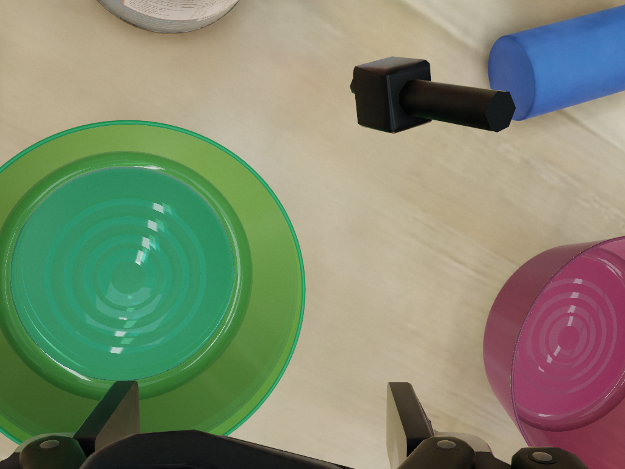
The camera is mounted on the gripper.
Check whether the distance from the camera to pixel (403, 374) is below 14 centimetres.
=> No.
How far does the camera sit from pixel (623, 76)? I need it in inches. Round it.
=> Pixel (623, 76) sits about 12 inches away.
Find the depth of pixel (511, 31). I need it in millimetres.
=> Roughly 334 millimetres from the viewpoint.
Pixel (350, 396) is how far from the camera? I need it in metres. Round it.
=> The depth is 0.34 metres.
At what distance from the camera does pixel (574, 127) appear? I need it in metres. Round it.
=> About 0.35 metres from the camera.
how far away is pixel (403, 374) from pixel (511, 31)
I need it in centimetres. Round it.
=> My estimate is 17 centimetres.
